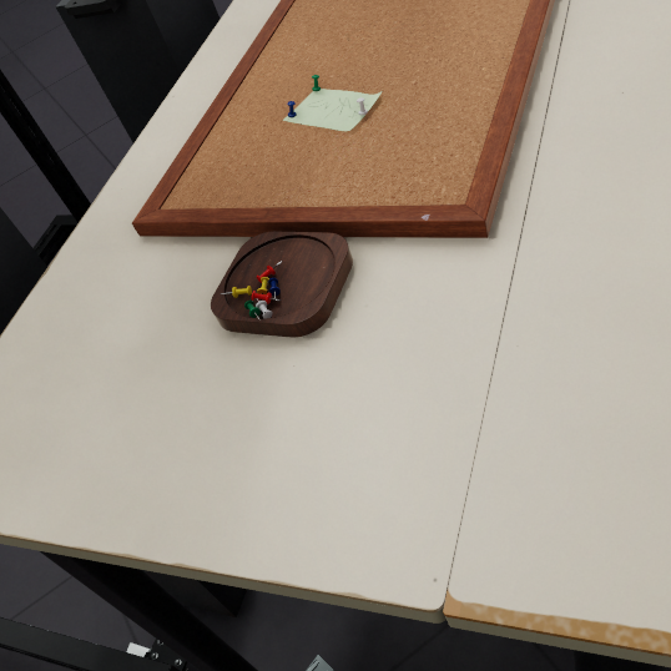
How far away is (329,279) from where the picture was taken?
0.51 meters

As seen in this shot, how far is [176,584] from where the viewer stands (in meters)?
1.15

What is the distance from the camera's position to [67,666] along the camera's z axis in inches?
44.44

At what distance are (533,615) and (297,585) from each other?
120 mm

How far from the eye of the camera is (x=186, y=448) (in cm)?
46.3

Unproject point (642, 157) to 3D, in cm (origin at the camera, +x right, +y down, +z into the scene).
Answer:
(21.4, -12.3, 52.0)

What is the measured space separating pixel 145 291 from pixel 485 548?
0.34 metres

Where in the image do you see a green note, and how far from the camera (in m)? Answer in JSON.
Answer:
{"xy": [326, 115], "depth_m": 0.648}

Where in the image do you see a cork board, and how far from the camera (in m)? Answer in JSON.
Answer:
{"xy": [444, 40], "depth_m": 0.677}

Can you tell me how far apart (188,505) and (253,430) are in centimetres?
6.0

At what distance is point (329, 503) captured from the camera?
407 millimetres

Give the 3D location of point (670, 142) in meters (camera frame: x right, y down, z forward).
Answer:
(0.234, -0.134, 0.522)

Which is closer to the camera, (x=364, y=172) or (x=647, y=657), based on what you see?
(x=647, y=657)

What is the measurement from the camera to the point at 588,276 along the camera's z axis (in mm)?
463

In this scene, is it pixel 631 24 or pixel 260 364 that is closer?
pixel 260 364

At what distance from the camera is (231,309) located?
516 millimetres

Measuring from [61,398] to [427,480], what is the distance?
28.0 cm

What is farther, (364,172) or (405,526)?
(364,172)

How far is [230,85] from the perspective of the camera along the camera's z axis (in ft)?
2.40

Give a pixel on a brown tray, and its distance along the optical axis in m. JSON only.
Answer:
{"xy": [311, 281], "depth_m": 0.517}
